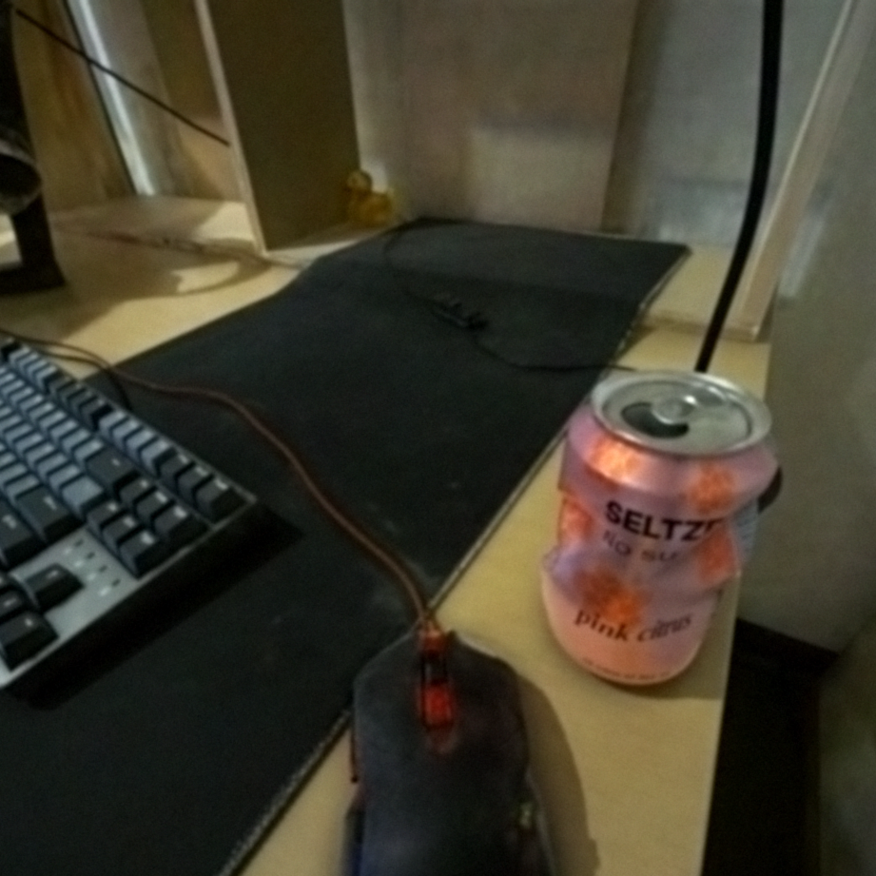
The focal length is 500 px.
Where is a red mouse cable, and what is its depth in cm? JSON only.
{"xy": [281, 445], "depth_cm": 34.8}
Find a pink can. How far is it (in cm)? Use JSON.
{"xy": [652, 524], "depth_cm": 15.5}
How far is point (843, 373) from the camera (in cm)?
67.5
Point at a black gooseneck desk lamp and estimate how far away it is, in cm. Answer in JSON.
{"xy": [768, 102], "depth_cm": 19.8}
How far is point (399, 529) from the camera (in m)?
0.292
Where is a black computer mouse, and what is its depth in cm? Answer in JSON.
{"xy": [449, 702], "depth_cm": 18.7}
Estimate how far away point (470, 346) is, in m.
0.469
